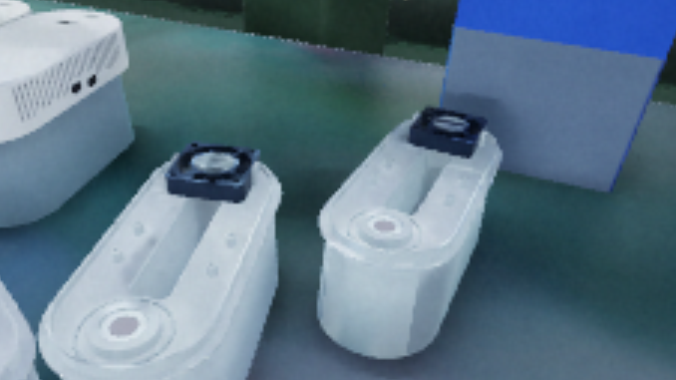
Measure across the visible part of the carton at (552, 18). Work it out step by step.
True size ≈ 13.4 cm
Edge pixels: (461, 0), (672, 42)
Size in pixels = √((672 − 461)² + (42 − 0)²) = 215 px
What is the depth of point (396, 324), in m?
0.267
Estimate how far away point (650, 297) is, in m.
0.329
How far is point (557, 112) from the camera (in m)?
0.403
